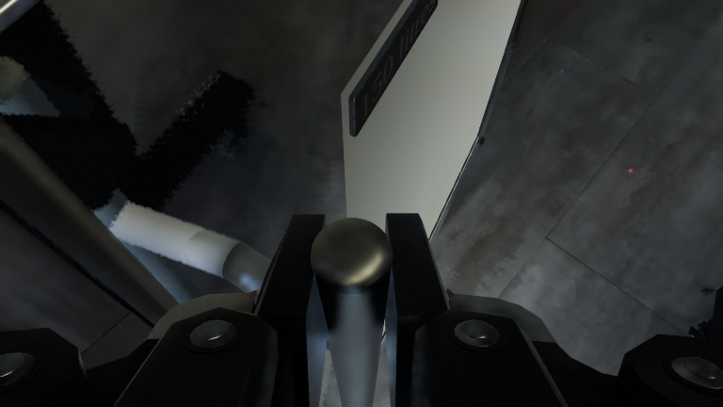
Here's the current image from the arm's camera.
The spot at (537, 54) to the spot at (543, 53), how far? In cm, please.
about 1.6 centimeters
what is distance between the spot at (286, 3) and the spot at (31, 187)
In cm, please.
about 5.6 centimeters
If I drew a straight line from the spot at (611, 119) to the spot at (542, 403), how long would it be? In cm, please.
about 117.8 centimeters
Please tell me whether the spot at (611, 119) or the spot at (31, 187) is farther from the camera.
the spot at (611, 119)
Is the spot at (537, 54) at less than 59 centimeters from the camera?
no
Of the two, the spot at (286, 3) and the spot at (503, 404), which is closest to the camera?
the spot at (503, 404)
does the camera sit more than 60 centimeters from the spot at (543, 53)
yes
